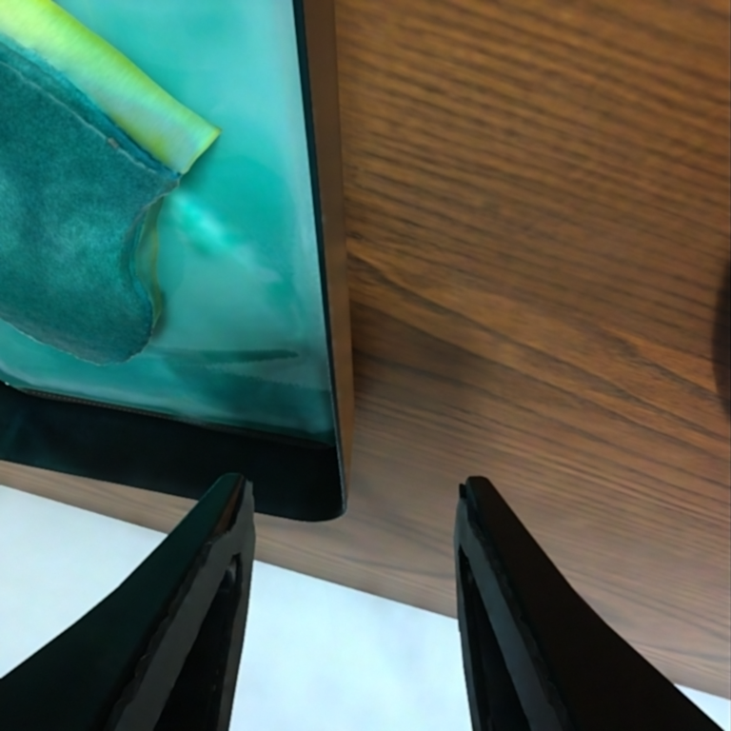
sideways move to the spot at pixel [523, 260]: right 1.9 inches
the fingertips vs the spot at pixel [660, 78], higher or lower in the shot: lower
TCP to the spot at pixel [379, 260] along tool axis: 4.1 inches
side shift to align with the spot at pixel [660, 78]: right 2.6 inches
